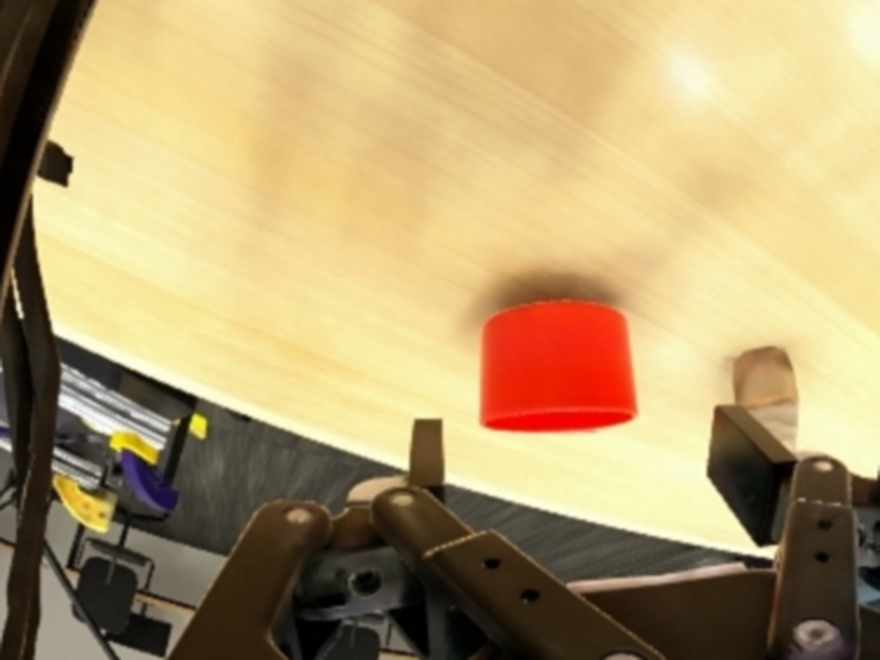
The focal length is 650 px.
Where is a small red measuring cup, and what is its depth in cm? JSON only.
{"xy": [576, 366], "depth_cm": 18.9}
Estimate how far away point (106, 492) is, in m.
0.620
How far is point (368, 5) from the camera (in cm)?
14.2
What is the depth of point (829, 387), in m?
0.255
